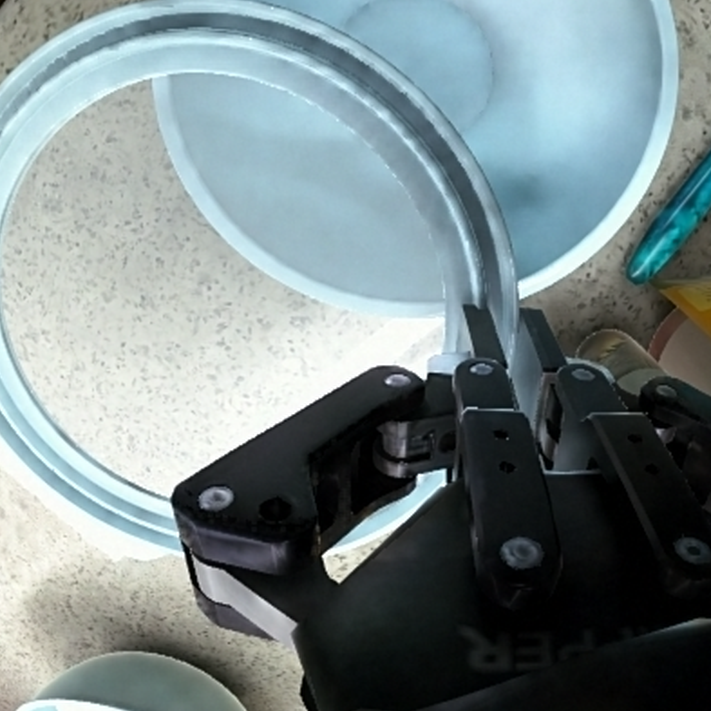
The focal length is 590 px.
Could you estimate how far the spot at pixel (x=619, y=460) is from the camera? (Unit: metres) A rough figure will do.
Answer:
0.09
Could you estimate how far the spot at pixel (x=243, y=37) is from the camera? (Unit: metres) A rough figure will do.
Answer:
0.13
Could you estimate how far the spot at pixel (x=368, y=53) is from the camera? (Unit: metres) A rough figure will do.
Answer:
0.13
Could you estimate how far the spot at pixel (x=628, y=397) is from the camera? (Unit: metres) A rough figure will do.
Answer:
0.13
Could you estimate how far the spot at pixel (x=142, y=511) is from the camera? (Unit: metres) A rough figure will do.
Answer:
0.21
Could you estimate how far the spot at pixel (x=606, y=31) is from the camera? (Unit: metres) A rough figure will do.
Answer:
0.19
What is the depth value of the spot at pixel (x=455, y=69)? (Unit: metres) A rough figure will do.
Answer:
0.25
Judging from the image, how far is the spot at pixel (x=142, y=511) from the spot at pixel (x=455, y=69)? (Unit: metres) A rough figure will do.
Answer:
0.23
